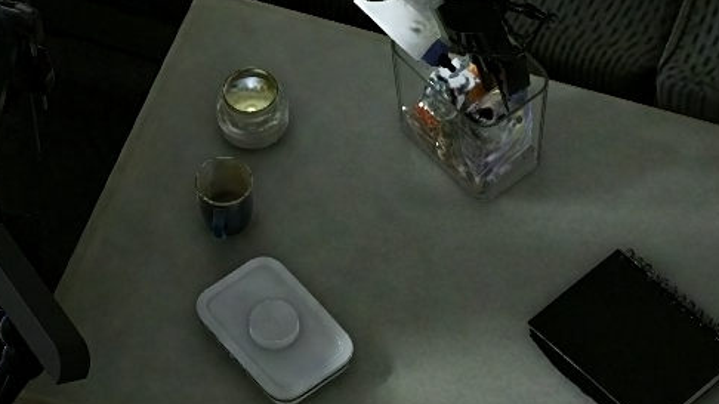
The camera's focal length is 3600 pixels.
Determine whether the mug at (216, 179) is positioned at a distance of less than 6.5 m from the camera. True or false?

true

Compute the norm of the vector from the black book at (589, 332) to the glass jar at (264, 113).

Just about 0.43 m.

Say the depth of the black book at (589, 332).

Somewhere near 3.71 m.

